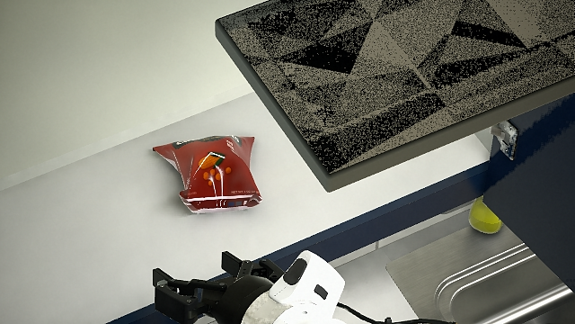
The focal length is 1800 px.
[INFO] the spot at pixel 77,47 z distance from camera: 2.0 metres.
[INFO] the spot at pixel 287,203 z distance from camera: 2.3 metres.
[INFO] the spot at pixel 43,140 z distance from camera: 2.0 metres.
